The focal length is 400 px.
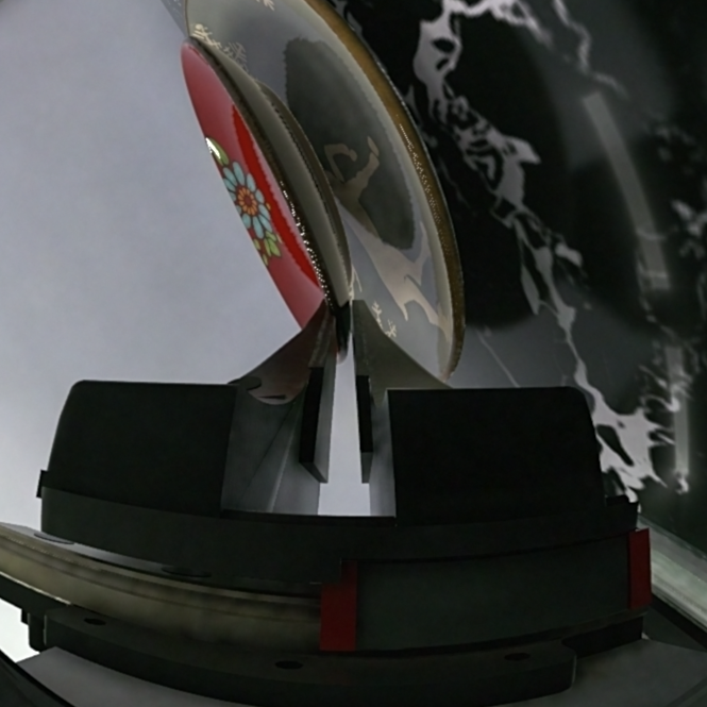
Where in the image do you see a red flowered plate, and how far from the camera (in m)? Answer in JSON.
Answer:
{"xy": [261, 173], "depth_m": 0.174}

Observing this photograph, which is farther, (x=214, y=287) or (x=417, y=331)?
(x=214, y=287)

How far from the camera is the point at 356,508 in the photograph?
1.566 ft

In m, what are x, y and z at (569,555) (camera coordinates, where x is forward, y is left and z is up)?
(0.028, -0.019, -0.018)

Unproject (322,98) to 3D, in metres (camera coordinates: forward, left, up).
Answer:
(0.120, 0.010, 0.090)

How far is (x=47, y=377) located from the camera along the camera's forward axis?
34.6cm

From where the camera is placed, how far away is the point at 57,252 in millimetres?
328

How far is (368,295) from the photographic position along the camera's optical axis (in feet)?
0.710

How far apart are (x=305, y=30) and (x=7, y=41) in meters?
0.526

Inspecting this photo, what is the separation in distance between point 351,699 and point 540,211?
96 mm

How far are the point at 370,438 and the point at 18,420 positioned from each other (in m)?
0.475

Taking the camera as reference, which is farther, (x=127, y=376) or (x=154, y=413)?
(x=127, y=376)

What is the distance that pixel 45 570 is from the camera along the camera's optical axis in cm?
3.1

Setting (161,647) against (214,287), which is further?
(214,287)

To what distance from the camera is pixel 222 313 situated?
392 mm

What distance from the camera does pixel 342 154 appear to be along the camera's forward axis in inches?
5.45

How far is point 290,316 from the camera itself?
41.3 centimetres

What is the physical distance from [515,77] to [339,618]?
92 mm
